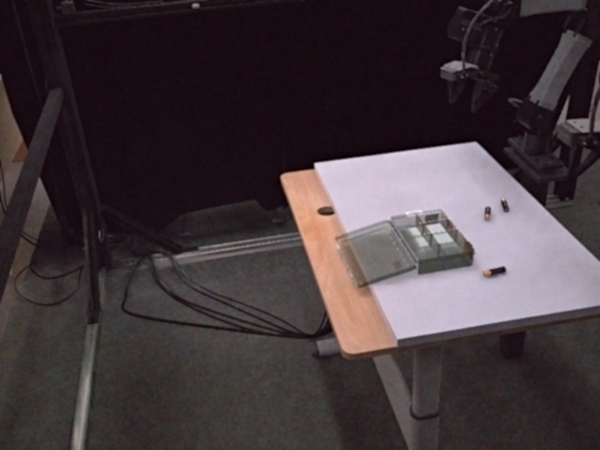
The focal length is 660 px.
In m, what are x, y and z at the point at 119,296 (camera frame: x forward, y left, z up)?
(2.574, 0.710, -0.280)

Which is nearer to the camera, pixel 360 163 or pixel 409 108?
pixel 360 163

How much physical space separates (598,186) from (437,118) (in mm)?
882

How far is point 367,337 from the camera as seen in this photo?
50.64 inches

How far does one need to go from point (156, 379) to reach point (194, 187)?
35.86 inches

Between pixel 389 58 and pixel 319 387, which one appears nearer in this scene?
pixel 319 387

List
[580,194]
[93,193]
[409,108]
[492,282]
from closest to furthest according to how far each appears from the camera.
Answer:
1. [492,282]
2. [93,193]
3. [409,108]
4. [580,194]

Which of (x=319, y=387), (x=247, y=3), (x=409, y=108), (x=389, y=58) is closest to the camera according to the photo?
(x=319, y=387)

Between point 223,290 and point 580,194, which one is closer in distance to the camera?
point 223,290

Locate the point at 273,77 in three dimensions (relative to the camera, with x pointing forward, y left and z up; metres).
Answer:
(2.589, 0.103, 0.581)

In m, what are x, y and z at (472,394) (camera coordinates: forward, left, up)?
(2.039, -0.535, -0.528)

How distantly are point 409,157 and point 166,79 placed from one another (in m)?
1.10

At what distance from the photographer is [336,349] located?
7.242ft

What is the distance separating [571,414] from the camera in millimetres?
1952

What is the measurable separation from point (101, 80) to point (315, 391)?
4.614 ft

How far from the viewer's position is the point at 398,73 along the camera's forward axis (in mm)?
2720

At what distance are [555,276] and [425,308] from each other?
30.3cm

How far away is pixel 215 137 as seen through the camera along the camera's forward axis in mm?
2697

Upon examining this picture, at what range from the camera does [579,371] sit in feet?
6.89

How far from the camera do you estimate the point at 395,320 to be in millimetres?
1293

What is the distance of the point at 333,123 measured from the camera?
2858 millimetres

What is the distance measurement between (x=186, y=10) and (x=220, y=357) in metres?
1.19

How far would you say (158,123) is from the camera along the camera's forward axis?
259.7 centimetres
